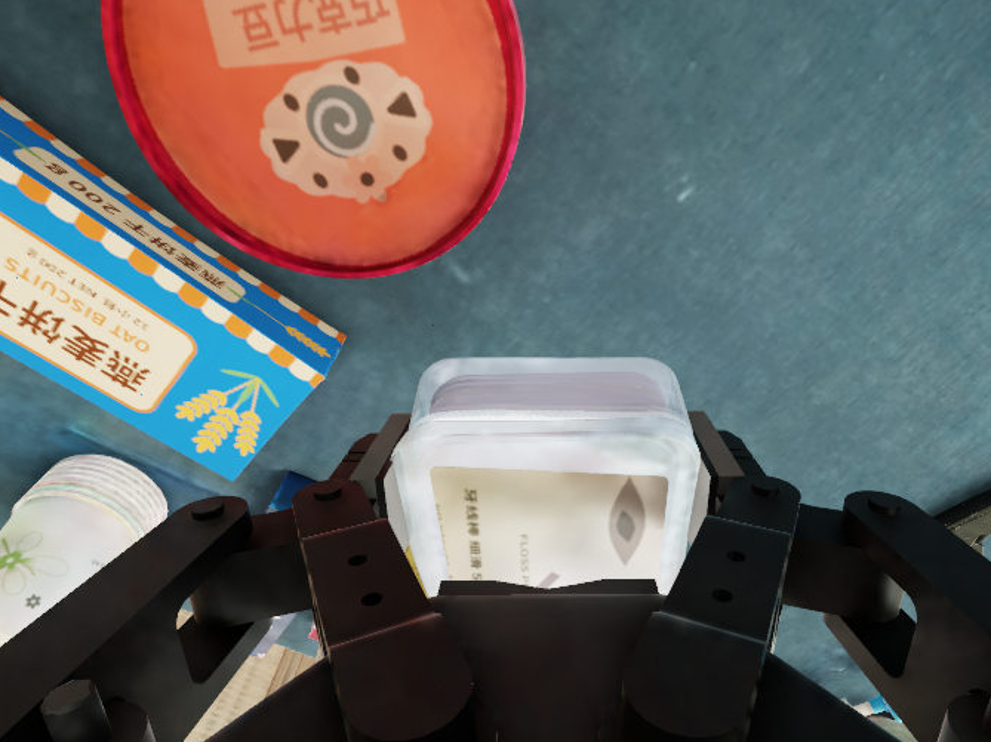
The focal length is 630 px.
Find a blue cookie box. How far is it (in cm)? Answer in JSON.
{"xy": [59, 291], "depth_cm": 28.7}
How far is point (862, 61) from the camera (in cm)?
27.7
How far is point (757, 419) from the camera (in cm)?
39.1
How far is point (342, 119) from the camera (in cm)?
18.4
